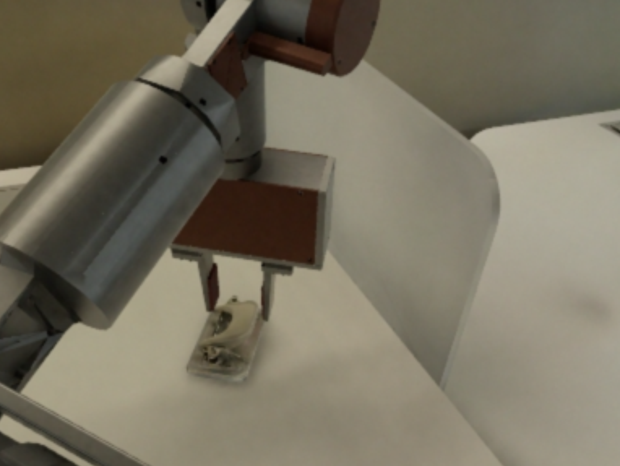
**Question:** Give me the range from the camera to the spot at (46, 20).
**Answer:** 94.5 centimeters.

**Question:** How far are the spot at (93, 179) and the spot at (336, 366) from each other?
**Answer:** 41.3 centimeters.

**Question:** How far does the spot at (187, 224) lie from the point of view of this shot?
**Answer:** 57.7 centimeters.

**Question:** Does the spot at (90, 314) lie beyond 23 centimeters of the camera? Answer yes or no.
**Answer:** Yes.

**Question:** Tell me how far into the scene the spot at (341, 286) sits, measured from the camera.
**Answer:** 81.0 centimeters.

**Question:** Quick check: how far is the spot at (130, 33) from the spot at (90, 314)?
**Answer:** 73.0 centimeters.

